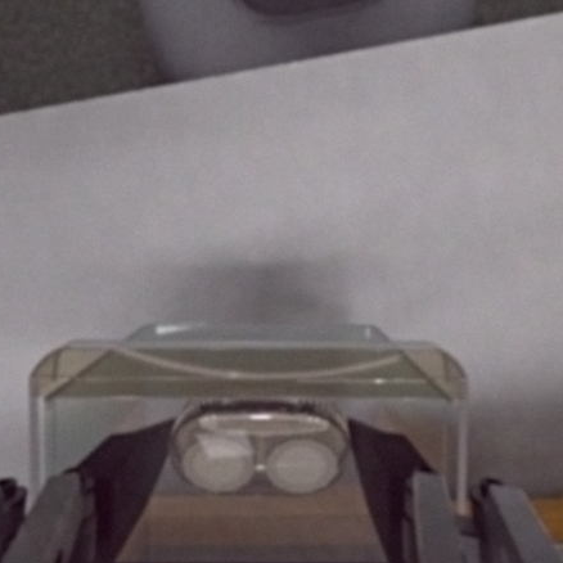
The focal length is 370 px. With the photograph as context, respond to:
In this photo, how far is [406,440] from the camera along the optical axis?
0.116 m

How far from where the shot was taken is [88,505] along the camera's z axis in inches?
3.41

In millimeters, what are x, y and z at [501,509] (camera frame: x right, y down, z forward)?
(37, 37, 69)

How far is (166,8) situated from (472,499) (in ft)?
2.169

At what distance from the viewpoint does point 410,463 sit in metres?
0.102

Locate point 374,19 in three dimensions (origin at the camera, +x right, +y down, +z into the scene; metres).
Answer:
(0.140, -0.399, 0.502)

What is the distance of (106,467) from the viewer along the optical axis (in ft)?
0.322

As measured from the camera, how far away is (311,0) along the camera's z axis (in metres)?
0.467

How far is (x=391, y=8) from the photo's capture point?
49.9 centimetres

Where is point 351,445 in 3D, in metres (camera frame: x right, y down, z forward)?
(0.025, 0.057, 0.144)

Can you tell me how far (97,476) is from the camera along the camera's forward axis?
94 mm

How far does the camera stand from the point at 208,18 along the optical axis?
19.65 inches

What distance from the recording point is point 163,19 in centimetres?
50.8
